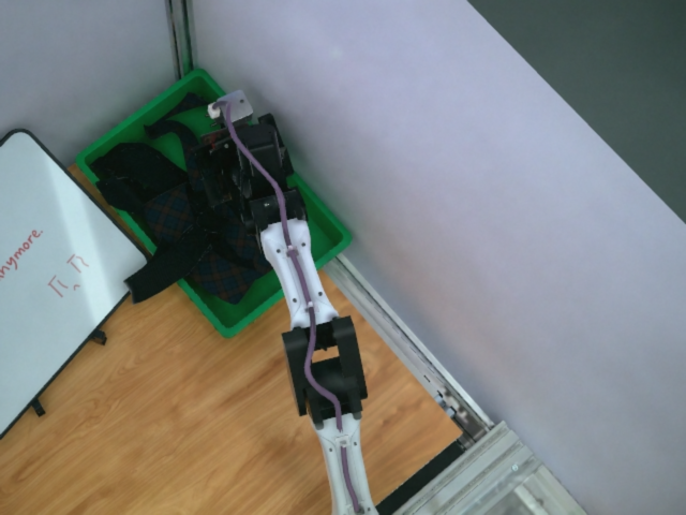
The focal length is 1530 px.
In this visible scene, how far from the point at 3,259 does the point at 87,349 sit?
195mm

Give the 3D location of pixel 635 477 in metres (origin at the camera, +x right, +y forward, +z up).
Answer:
(0.376, 1.974, -0.284)

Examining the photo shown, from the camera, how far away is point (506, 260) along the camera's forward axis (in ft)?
6.04

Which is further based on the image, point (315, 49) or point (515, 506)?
point (515, 506)

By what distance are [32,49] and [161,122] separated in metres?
0.38

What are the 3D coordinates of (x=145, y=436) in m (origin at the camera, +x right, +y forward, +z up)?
(-0.290, 2.251, -0.262)

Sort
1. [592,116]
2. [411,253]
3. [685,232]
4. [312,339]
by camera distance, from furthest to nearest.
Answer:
[592,116], [411,253], [312,339], [685,232]

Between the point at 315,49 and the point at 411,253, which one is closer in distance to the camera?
the point at 315,49

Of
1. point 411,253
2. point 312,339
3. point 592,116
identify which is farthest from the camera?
point 592,116

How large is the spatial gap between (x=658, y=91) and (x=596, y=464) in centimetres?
144.8

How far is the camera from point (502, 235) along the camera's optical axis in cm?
180.0

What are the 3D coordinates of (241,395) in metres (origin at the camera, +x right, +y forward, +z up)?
(-0.151, 2.278, -0.205)

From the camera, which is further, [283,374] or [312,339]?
[283,374]

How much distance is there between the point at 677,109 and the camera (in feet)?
10.85

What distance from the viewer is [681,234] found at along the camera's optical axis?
1.42 m

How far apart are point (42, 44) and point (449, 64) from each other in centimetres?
69.9

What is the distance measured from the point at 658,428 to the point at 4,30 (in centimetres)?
95.9

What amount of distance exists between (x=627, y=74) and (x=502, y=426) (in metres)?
1.29

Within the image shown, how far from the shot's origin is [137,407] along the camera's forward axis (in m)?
2.27

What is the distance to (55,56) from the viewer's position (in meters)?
2.12

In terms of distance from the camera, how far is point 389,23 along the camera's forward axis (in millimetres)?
1662

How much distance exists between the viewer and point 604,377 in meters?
1.83

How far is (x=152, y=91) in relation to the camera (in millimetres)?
2428
